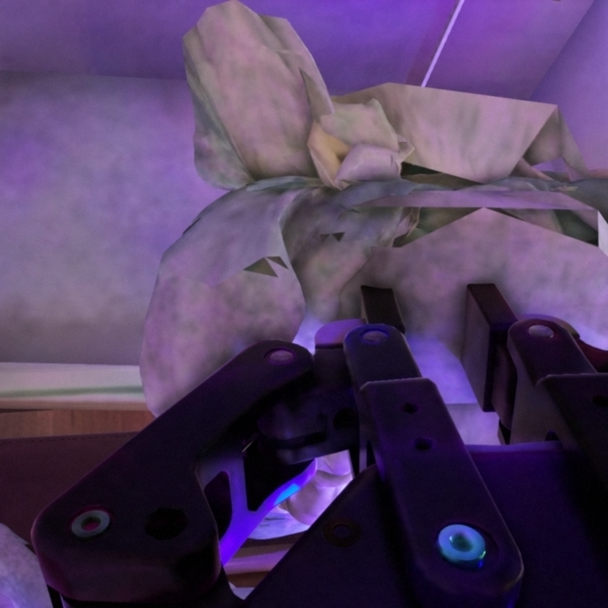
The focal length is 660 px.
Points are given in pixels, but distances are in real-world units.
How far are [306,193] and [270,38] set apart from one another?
4.2cm

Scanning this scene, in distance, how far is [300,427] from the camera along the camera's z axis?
0.123 meters

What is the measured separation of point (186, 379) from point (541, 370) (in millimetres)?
71

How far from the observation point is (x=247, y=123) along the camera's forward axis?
16.6cm

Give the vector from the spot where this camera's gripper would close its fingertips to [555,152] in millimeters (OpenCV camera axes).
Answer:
(41, -41, 12)

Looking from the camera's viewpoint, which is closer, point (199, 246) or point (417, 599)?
point (417, 599)

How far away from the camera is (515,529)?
84mm

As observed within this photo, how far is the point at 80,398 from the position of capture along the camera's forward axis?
1.194 metres

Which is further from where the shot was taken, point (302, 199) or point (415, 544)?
point (302, 199)

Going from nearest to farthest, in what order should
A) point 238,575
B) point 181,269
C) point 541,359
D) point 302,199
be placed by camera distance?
point 541,359 → point 181,269 → point 302,199 → point 238,575

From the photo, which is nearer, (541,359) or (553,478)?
(553,478)

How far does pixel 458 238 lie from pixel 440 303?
0.62 inches

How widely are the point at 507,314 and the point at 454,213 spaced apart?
0.133 feet

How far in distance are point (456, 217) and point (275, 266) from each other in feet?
0.186

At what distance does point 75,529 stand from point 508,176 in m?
0.145

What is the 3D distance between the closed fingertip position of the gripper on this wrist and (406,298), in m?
0.018

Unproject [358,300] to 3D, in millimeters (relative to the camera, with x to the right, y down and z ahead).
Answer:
(13, -1, 157)

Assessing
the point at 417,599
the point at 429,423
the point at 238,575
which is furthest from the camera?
the point at 238,575

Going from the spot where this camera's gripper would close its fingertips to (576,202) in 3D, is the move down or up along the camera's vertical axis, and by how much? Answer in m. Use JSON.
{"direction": "up", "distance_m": 0.024}

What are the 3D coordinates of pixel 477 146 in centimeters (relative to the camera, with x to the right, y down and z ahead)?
(4.6, -4.2, 17.6)

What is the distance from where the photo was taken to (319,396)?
0.121 m

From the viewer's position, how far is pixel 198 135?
16.2 cm

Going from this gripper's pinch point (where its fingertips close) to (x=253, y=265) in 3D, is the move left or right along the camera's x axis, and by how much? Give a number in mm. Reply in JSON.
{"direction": "left", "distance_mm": 43}

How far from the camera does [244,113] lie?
6.50 inches

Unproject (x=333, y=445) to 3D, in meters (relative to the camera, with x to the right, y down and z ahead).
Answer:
(0.006, 0.027, 0.127)

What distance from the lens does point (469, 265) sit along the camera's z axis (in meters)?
0.153

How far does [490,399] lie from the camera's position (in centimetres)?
14.2
